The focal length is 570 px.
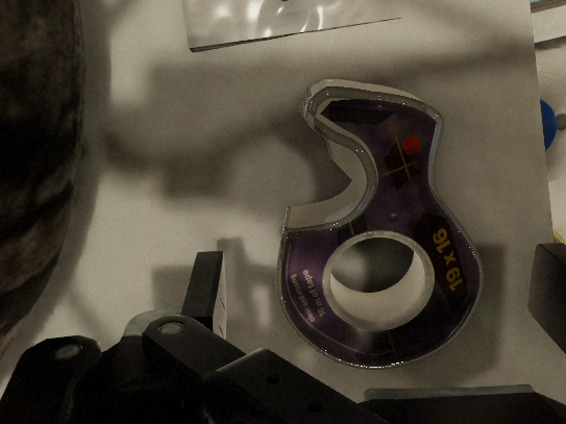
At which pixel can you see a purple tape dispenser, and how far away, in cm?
[399,183], 14.4 cm

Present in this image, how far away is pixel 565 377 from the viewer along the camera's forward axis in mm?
183

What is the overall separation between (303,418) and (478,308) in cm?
11.5

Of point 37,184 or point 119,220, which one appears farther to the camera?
point 119,220

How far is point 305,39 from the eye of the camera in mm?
160

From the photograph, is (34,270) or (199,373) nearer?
(199,373)

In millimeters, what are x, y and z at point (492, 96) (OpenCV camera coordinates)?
(59, -33, 161)

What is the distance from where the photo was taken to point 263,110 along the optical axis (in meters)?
0.166

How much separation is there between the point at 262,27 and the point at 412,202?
63mm

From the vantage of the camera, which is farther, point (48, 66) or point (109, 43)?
point (109, 43)

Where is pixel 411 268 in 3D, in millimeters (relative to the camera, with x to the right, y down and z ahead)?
(39, 17, 173)

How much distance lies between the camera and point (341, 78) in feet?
0.531

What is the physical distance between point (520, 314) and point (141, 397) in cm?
12.4

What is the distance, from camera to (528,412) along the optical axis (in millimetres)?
92

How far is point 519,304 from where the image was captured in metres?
0.177

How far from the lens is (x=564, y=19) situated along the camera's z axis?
233mm

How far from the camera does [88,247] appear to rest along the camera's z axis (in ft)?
0.592
